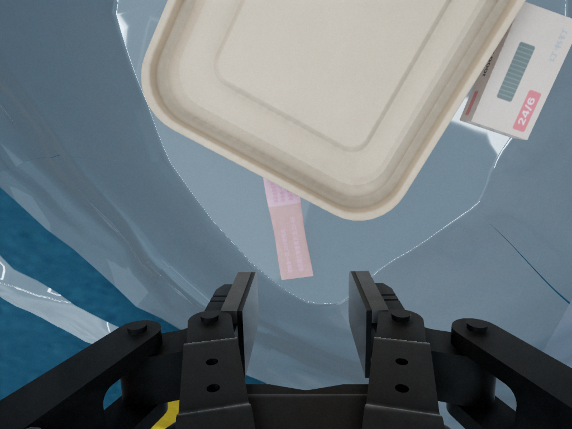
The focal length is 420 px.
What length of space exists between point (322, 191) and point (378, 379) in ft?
0.393

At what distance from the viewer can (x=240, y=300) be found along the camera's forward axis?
13.1 centimetres

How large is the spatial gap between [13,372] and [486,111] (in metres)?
0.310

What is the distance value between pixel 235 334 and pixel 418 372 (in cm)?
5.6

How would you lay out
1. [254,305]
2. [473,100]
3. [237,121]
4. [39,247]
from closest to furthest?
[254,305] < [237,121] < [473,100] < [39,247]

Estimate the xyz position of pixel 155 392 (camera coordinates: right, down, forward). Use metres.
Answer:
(-0.034, 0.047, 0.109)

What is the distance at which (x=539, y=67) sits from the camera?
0.194 m

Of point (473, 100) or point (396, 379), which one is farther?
point (473, 100)

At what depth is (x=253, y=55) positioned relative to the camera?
0.164 metres

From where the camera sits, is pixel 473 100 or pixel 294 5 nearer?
pixel 294 5

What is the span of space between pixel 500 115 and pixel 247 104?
0.398 ft

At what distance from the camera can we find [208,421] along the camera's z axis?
6.5cm

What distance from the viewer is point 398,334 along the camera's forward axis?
105 mm

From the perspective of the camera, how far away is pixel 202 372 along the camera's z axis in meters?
0.083

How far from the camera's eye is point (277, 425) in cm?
7.6

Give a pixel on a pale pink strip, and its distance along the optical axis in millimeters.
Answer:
(298, 255), 230 millimeters

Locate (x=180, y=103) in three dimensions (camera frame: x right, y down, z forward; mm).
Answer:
(-45, -48, 180)

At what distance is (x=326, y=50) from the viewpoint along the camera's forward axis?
6.43 inches
